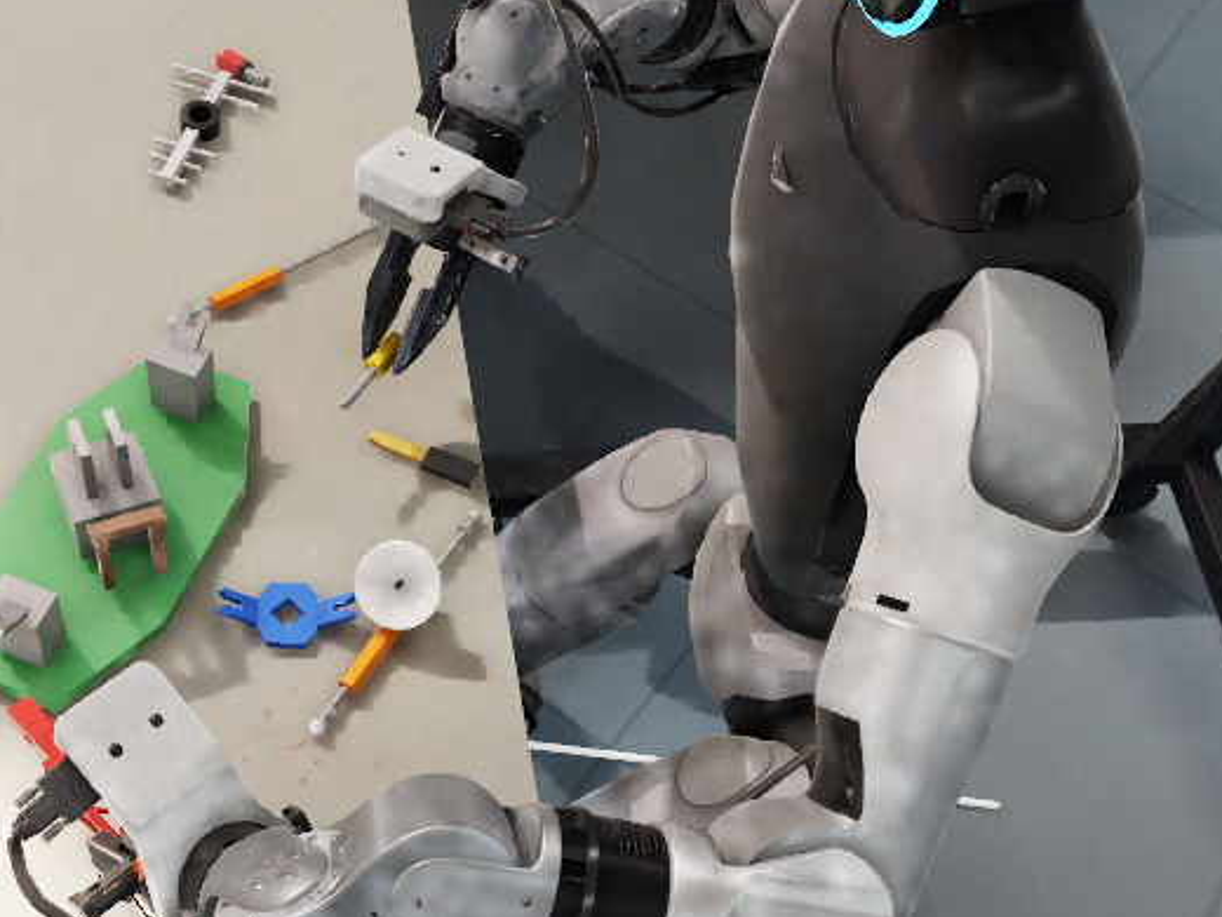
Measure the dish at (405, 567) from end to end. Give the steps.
Real size ≈ 4.7 cm
Edges: (399, 540), (399, 629)
Apparent size = 629 − 540 = 89 px
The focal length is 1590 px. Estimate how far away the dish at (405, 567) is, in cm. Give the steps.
Distance from the camera = focal length × real size ÷ apparent size = 1590 × 4.7 ÷ 89 = 84.0 cm
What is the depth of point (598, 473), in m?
1.074
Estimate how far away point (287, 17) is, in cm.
108.2
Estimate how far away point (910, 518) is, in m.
0.572
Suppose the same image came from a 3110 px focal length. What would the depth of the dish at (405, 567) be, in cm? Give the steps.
Distance from the camera = focal length × real size ÷ apparent size = 3110 × 4.7 ÷ 89 = 164.2 cm
